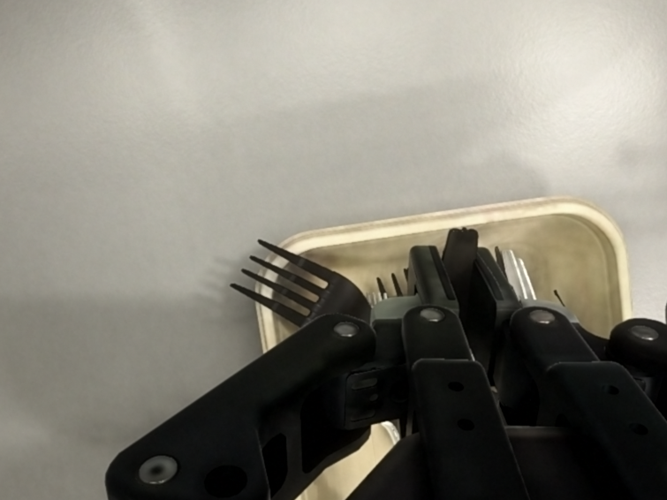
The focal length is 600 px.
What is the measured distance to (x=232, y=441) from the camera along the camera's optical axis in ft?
0.292

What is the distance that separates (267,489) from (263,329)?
165 millimetres

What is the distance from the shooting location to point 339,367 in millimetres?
112

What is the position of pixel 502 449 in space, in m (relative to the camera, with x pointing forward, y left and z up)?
(0.083, -0.023, -0.028)

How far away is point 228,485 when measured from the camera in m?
0.086

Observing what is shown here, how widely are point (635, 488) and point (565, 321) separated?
49 mm

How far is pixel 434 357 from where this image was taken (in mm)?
110

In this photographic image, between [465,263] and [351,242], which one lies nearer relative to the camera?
[465,263]

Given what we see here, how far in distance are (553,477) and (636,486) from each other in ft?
0.040

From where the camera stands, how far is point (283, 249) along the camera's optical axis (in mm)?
236

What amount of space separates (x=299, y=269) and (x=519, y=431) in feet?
0.560

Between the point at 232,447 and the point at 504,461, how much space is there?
39 mm

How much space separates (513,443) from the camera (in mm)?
94

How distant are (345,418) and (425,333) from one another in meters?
0.024

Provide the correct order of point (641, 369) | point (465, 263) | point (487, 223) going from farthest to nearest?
1. point (487, 223)
2. point (465, 263)
3. point (641, 369)

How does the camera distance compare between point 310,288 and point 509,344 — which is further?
point 310,288

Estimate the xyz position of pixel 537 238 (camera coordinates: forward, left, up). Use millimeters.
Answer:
(272, -92, 5)

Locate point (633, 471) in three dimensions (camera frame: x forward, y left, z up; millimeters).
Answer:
(80, -40, -29)

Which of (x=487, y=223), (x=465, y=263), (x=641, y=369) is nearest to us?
(x=641, y=369)

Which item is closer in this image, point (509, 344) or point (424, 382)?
point (424, 382)

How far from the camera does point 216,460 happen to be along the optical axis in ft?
0.280

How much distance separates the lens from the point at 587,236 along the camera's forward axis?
0.823ft

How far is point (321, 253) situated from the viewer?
25.6 cm
